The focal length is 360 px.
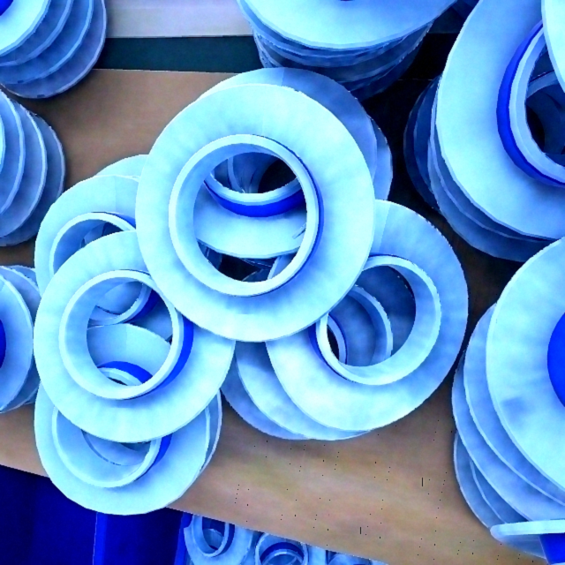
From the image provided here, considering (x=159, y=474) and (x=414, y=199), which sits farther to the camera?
(x=414, y=199)

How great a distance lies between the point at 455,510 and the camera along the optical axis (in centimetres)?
28.0

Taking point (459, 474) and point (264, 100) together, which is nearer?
point (264, 100)

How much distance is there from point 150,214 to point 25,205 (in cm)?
18.8

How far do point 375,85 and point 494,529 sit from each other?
0.308 metres

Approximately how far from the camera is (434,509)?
0.928 feet

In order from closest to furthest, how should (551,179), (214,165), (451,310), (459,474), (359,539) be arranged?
(551,179), (214,165), (451,310), (459,474), (359,539)

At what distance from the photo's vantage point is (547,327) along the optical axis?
0.174 meters

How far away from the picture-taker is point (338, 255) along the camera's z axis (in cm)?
19.1

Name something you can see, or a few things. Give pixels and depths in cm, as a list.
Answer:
- heaped blue ring [91, 272]: 23.9 cm

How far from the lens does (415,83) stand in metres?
0.284

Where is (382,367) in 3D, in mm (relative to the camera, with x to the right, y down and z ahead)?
(63, 53, 224)

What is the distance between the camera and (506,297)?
0.585 feet

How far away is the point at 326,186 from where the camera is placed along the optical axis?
187mm

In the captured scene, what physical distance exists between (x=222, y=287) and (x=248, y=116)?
9.0 cm

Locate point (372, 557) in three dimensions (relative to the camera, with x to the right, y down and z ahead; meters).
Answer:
(0.073, 0.224, 0.292)

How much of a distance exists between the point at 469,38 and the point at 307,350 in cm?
17.8

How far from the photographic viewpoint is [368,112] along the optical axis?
29.0 cm
